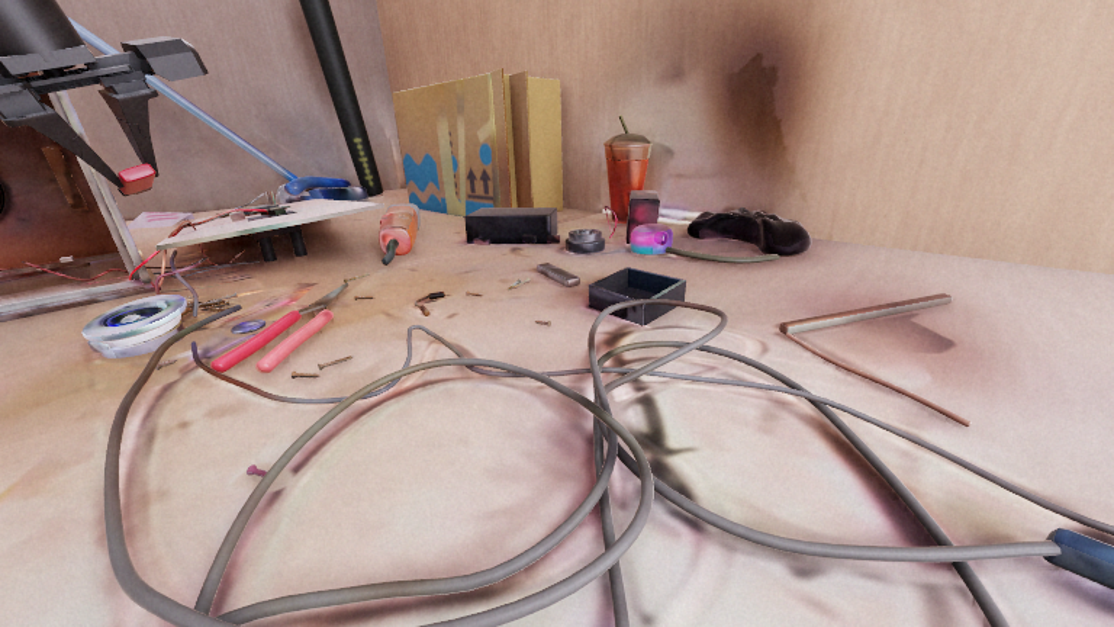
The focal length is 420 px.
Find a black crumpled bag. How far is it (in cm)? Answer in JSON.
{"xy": [756, 224], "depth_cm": 66.3}
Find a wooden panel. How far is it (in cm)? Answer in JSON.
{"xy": [289, 224], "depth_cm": 52.2}
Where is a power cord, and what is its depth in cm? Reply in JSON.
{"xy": [1074, 555], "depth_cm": 16.8}
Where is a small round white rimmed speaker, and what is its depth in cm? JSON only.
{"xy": [132, 331], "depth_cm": 36.3}
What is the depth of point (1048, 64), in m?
0.481
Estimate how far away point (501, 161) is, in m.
0.830
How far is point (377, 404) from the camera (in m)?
0.297
